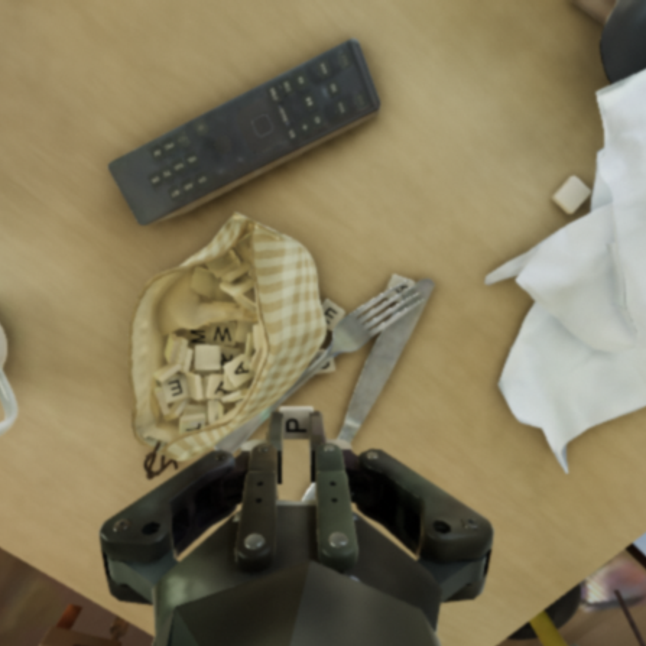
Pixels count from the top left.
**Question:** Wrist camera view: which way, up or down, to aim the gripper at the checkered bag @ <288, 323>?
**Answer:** Up

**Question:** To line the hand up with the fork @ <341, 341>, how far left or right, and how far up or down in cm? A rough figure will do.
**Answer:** 4cm right / 2cm up

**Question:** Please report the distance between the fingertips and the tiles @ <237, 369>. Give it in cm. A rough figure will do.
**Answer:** Approx. 9cm

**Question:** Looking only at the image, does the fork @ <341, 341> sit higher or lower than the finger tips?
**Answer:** Higher

